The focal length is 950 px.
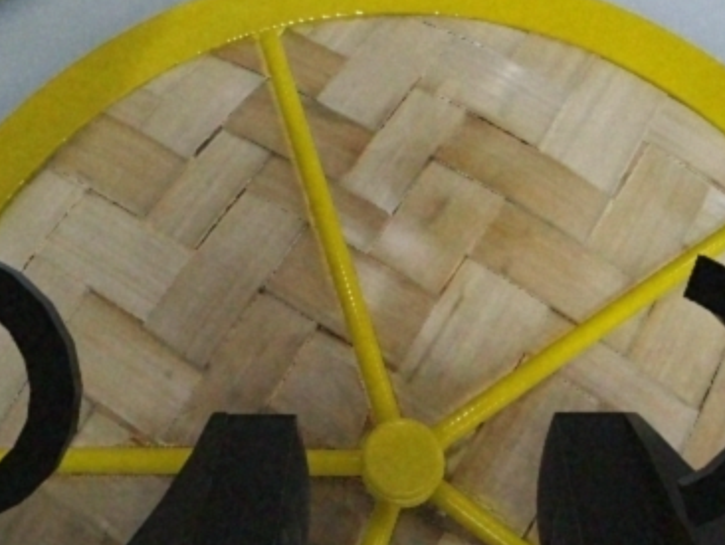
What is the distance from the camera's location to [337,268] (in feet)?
0.55

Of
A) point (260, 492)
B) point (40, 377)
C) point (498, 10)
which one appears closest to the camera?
point (40, 377)

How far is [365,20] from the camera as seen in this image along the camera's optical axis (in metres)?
0.20

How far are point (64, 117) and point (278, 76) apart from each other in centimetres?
4.4

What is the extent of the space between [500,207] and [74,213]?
0.266 feet

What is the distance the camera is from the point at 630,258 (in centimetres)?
17.2

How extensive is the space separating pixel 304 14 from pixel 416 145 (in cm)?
4.1

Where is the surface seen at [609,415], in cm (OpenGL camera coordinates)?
(3.4, -2.0, -13.0)

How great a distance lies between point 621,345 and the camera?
0.541ft

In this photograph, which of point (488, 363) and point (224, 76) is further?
point (224, 76)

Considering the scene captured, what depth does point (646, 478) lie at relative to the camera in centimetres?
11.5

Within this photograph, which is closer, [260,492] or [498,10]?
[260,492]

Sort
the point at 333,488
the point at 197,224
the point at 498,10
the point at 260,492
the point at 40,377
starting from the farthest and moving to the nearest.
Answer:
the point at 498,10 → the point at 197,224 → the point at 333,488 → the point at 260,492 → the point at 40,377

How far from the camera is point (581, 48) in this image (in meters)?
0.20

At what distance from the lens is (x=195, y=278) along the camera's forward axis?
0.564 ft

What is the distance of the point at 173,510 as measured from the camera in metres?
0.11

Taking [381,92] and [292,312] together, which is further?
[381,92]

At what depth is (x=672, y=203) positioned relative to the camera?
0.18 meters

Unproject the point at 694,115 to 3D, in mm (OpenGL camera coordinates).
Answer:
(67, 32, -190)

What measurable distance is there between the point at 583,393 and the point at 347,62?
8.1 cm

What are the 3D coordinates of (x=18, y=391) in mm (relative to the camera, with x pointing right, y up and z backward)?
(-62, -21, -174)

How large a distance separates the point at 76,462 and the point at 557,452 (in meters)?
0.09

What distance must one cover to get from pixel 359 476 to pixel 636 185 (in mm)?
76
